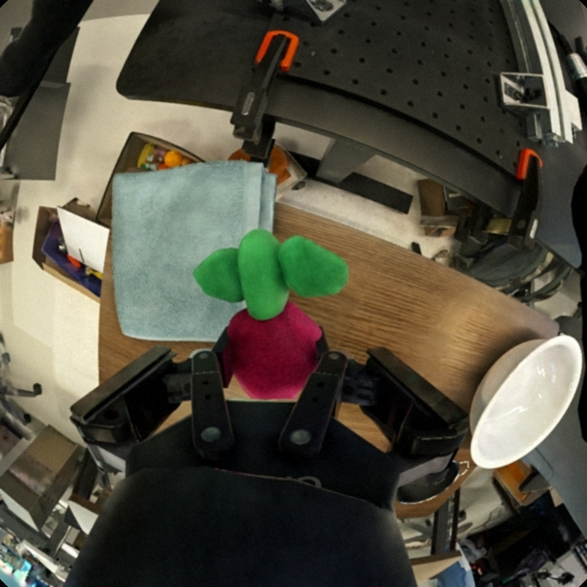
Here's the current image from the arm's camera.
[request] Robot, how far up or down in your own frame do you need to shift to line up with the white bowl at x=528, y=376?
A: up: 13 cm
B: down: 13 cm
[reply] B
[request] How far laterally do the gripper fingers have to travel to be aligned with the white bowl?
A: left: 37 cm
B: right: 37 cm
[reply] B
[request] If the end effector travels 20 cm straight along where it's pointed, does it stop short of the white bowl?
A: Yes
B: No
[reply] B
